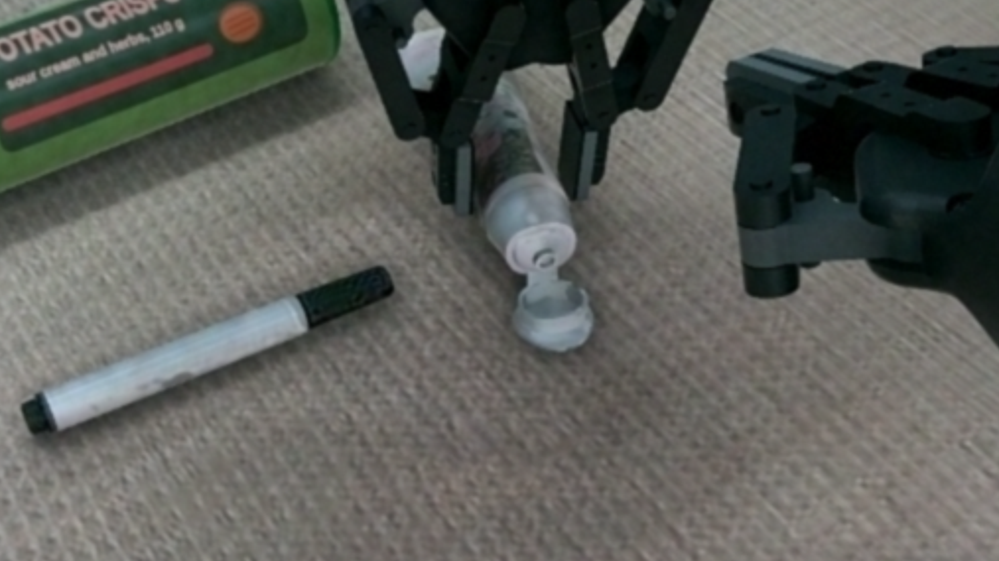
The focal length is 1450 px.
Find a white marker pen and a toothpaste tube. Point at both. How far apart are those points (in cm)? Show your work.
White marker pen: at (219, 339), depth ~ 53.7 cm
Toothpaste tube: at (523, 172), depth ~ 56.2 cm
Offset across the image ~ 13.0 cm
Depth offset = 56.2 - 53.7 = 2.5 cm
Total distance = sqrt(offset across the image**2 + depth offset**2) = sqrt(13.0**2 + 2.5**2) = 13.2 cm
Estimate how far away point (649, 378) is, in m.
0.542
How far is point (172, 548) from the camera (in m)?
0.491
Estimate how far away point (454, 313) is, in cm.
56.6
